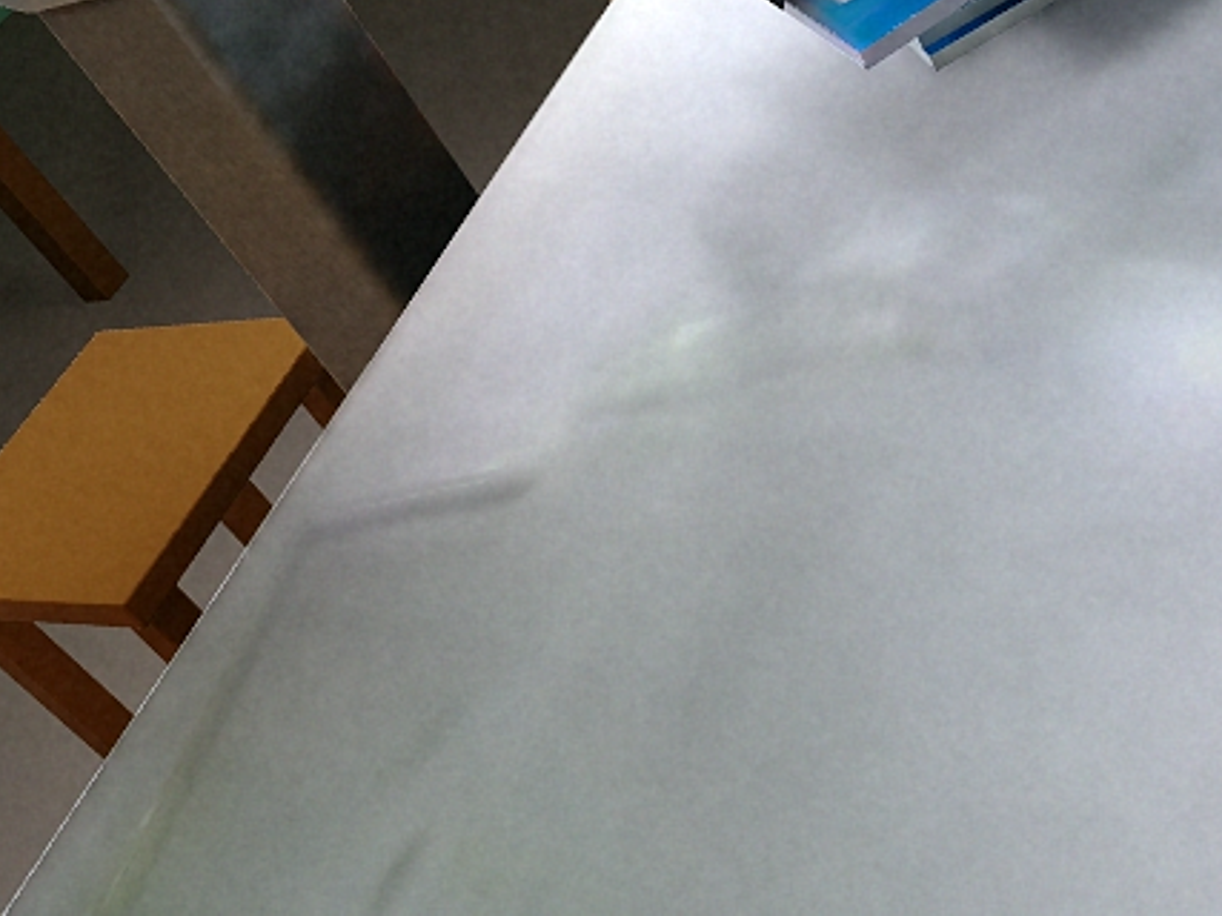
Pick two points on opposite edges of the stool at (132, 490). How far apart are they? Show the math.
Physical size ≈ 36.6 cm
Endpoints: (0, 669), (262, 318)
Apparent size = √((262 − 0)² + (669 − 318)²) = 438 px
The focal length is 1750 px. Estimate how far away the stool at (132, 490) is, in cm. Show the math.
Distance from the camera = focal length × physical size ÷ apparent size = 1750 × 36.6 ÷ 438 = 146.2 cm
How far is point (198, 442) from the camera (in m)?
1.384
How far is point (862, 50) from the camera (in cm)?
61.4
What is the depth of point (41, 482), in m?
1.444
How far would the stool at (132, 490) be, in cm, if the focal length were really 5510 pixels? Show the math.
Distance from the camera = focal length × physical size ÷ apparent size = 5510 × 36.6 ÷ 438 = 460.4 cm
